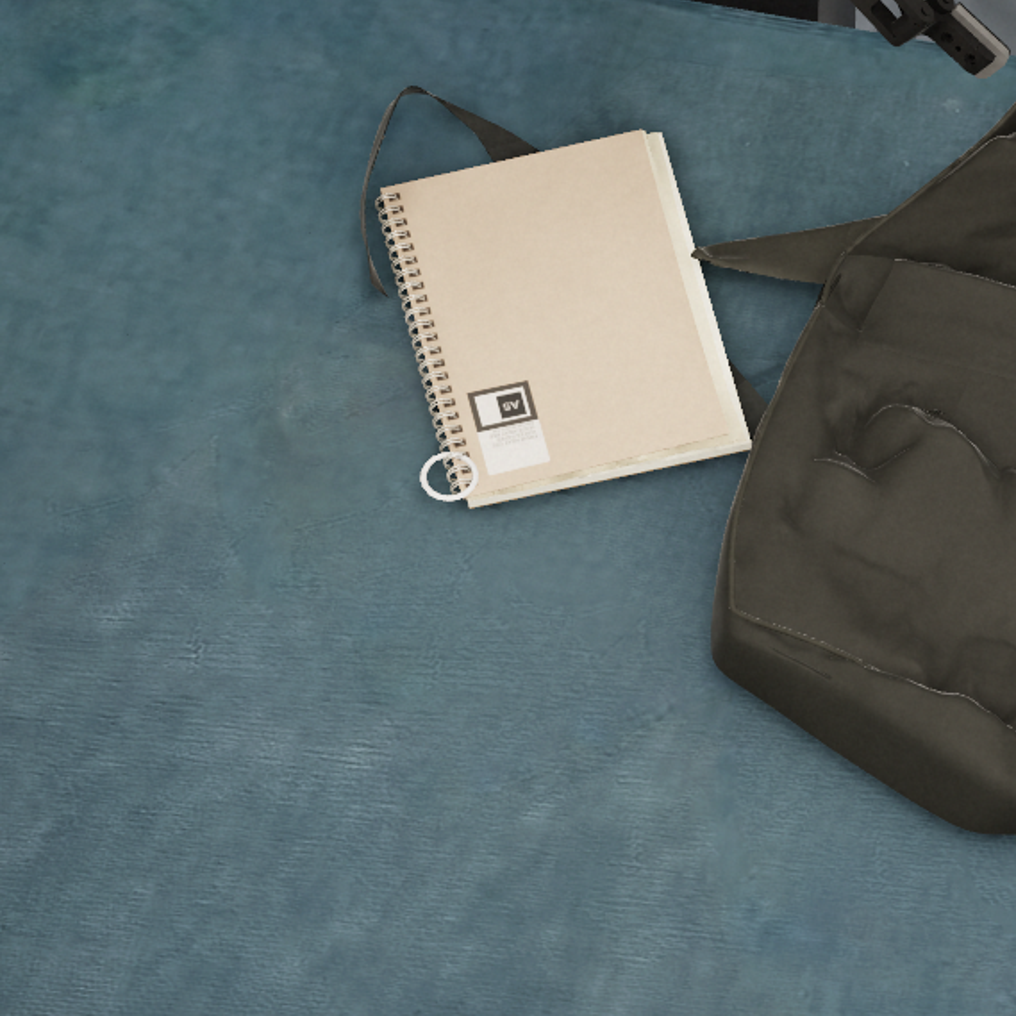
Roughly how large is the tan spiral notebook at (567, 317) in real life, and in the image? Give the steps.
Real size ≈ 15.7 cm
Opposite edges: (416, 351), (705, 287)
Apparent size = √((705 − 416)² + (351 − 287)²) = 296 px
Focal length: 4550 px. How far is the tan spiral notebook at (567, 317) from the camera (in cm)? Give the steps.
Distance = focal length × real size ÷ apparent size = 4550 × 15.7 ÷ 296 = 241.3 cm
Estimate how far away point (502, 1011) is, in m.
2.193
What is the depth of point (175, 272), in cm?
243.1
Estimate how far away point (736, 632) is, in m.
2.268
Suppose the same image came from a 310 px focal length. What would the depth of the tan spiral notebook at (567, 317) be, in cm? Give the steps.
Distance = focal length × real size ÷ apparent size = 310 × 15.7 ÷ 296 = 16.4 cm
